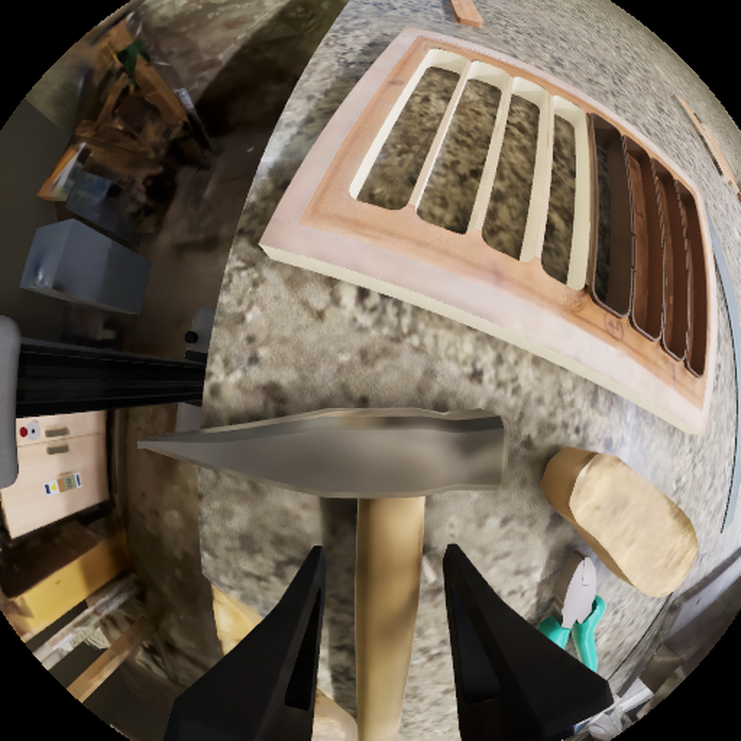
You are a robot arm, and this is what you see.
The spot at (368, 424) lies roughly 2 in from the fingertips.
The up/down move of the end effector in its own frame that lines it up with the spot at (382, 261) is 4 in up.
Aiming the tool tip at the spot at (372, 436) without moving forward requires 0 in to the left and 2 in up.
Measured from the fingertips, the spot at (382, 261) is 4 in away.
